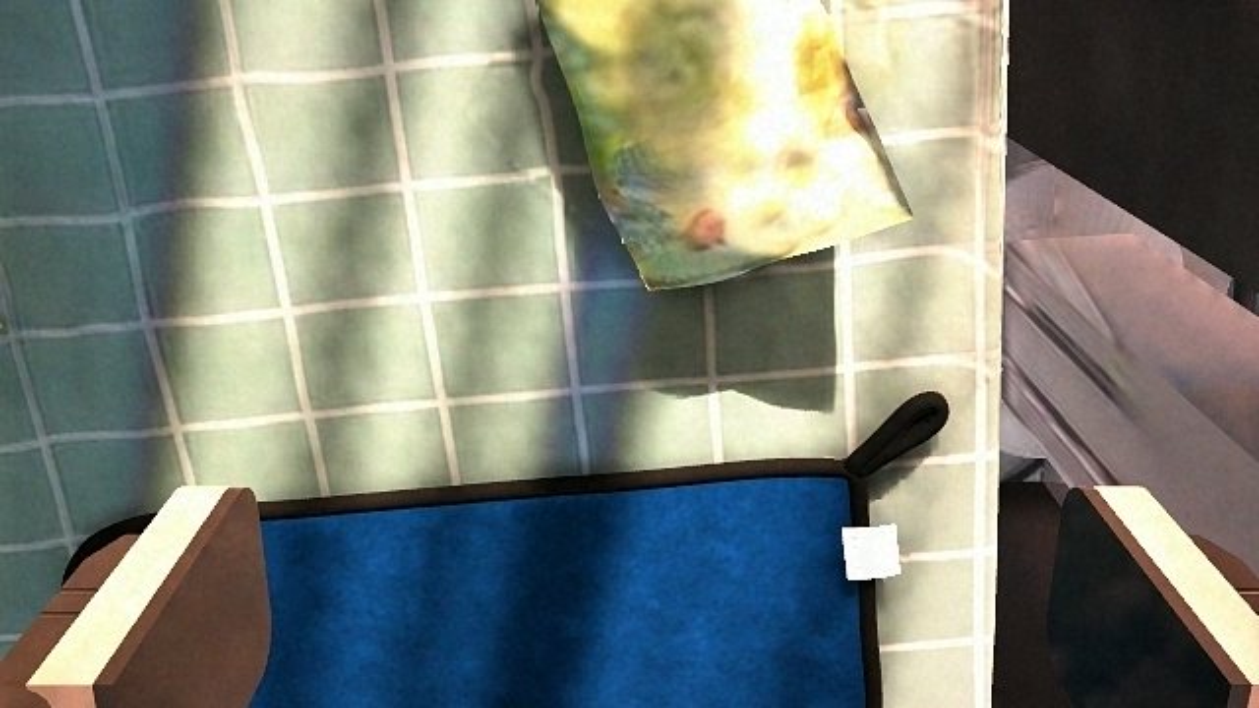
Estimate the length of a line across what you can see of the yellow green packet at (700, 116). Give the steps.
Real span: about 8.5 cm
Edge pixels: (586, 154), (849, 69)
Apparent span = sqrt((849 - 586)^2 + (154 - 69)^2) = 276 px
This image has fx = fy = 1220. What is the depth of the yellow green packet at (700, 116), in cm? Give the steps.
Distance from the camera = focal length * real span / apparent span = 1220 * 8.5 / 276 = 37.6 cm
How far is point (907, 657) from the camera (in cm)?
46.6
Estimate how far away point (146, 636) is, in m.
0.100
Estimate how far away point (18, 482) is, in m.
0.435
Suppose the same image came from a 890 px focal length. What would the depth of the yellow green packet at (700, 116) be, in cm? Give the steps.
Distance from the camera = focal length * real span / apparent span = 890 * 8.5 / 276 = 27.4 cm
